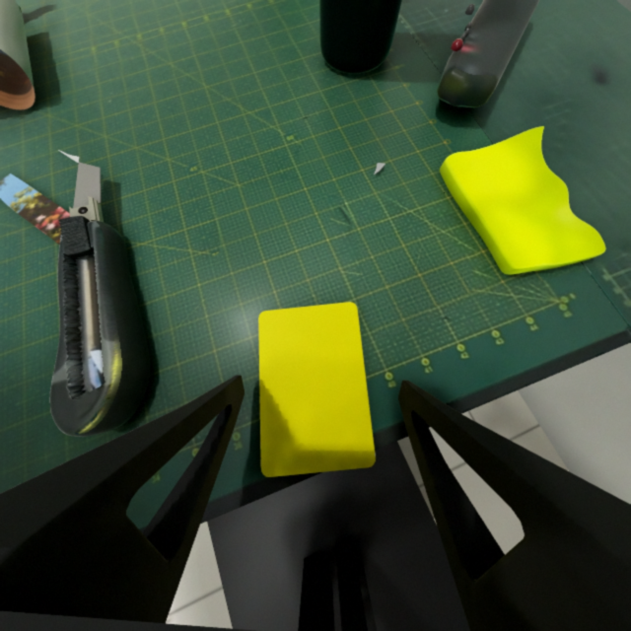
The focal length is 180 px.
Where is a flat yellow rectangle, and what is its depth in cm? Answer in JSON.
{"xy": [325, 433], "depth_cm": 10.8}
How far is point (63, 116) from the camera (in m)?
0.179
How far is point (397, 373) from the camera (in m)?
0.118
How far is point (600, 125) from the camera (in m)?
0.157
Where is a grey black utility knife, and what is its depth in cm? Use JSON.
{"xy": [109, 394], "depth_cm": 10.1}
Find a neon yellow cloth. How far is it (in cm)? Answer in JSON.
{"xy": [496, 194], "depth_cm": 13.5}
